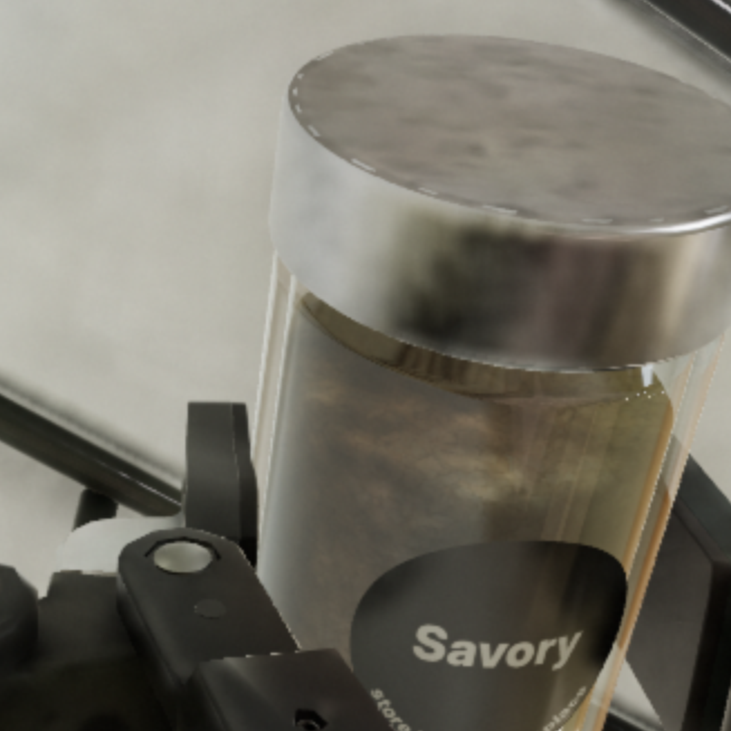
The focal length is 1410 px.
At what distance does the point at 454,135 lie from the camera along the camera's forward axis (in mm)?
124

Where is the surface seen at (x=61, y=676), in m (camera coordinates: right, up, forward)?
(-0.025, -0.026, 0.115)

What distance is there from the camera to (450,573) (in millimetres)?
131

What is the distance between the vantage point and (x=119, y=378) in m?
0.214

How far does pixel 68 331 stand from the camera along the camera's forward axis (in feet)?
0.683

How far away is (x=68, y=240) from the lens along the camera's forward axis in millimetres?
200

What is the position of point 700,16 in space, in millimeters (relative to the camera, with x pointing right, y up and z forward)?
(44, 46, 193)

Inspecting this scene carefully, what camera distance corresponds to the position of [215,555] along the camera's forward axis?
12.4cm

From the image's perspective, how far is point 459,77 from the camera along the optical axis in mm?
137

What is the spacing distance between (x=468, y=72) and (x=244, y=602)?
5.6 centimetres

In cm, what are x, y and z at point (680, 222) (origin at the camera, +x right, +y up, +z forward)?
(2.5, 1.1, 11.5)

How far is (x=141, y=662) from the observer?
11.4 cm

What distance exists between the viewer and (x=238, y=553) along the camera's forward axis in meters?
0.124
